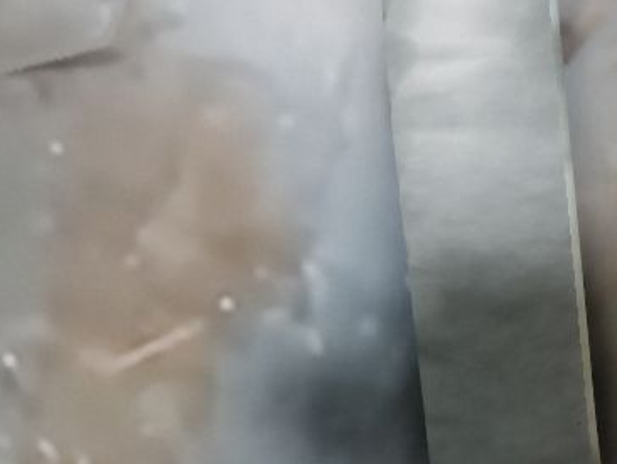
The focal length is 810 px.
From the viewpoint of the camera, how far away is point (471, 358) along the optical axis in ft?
0.358

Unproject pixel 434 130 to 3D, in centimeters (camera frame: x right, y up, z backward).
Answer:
(1.7, 1.3, -10.5)

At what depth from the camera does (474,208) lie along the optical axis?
10.6 cm

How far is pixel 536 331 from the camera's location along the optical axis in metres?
0.108

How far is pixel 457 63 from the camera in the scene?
4.08 inches

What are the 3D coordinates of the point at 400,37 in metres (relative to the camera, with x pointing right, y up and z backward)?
(0.012, 0.025, -0.105)

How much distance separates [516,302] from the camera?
10.7cm

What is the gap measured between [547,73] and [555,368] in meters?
0.039

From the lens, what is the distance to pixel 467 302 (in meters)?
0.108

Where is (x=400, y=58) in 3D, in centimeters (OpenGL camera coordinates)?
(1.2, 2.3, -10.6)

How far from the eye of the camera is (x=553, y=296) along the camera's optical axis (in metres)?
0.107

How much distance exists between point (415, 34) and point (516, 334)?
4.2cm

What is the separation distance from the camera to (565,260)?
0.107m

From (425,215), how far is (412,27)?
0.025 m

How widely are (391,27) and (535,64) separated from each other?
0.019 m

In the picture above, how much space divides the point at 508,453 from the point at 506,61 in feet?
0.173

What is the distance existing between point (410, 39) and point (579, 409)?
55 millimetres

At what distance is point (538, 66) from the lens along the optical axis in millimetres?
103
